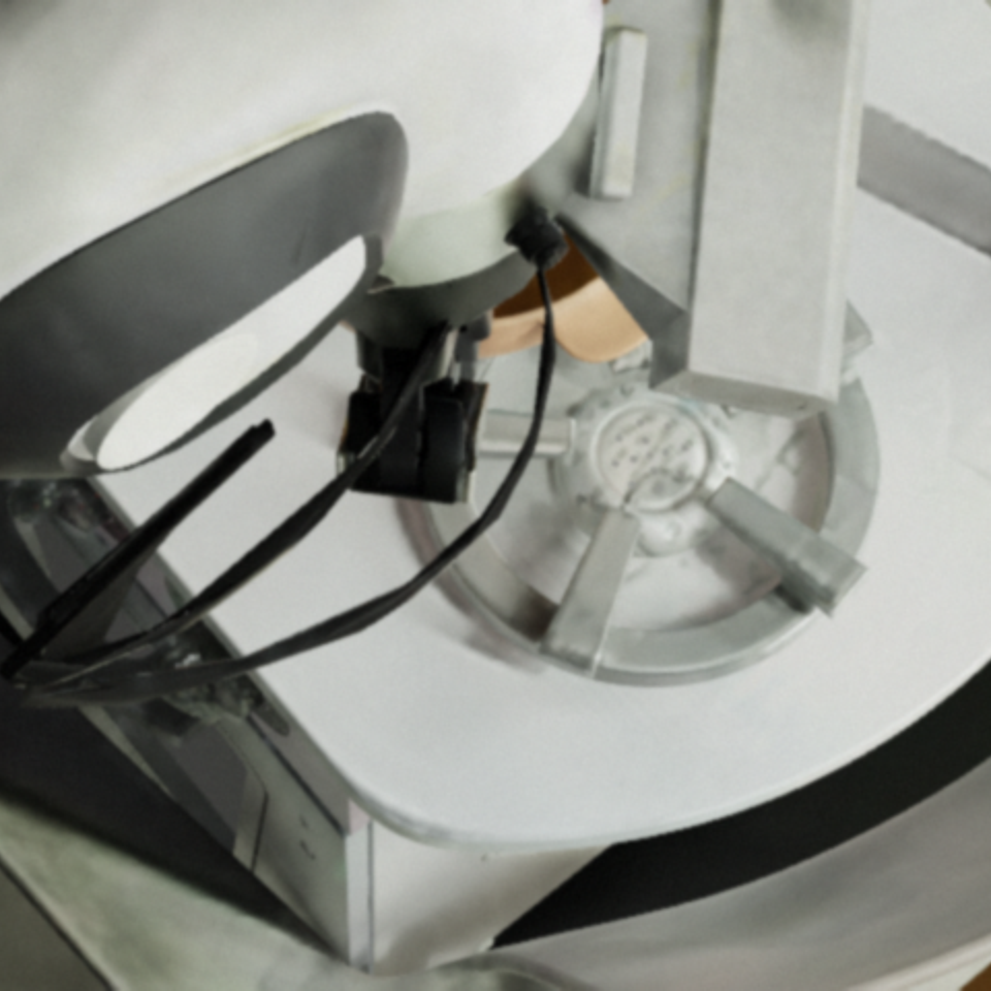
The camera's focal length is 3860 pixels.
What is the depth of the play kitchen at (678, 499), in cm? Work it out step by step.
Actual size ≈ 9.1 cm
Edge pixels: (633, 381), (743, 669)
Apparent size = sqrt((743 - 633)^2 + (669 - 381)^2) = 308 px
Depth = focal length * actual size / apparent size = 3860 * 9.1 / 308 = 114.0 cm
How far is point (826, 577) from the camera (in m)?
1.075
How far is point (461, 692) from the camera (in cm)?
108.6
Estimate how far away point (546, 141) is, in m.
0.787
